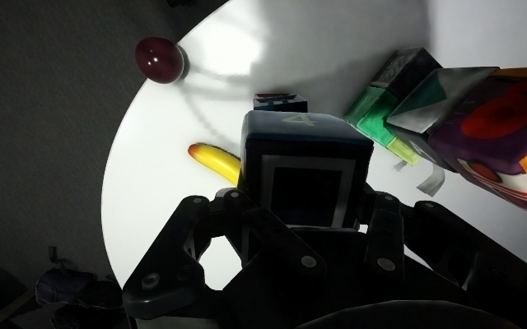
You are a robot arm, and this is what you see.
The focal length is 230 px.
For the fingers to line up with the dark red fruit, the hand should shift 0.149 m left.
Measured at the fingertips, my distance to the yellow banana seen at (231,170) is 0.174 m.
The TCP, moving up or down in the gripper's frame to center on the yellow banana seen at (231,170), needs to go 0.062 m down.
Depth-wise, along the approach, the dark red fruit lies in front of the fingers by 0.131 m.
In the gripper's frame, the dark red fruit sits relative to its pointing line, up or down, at 0.084 m up.
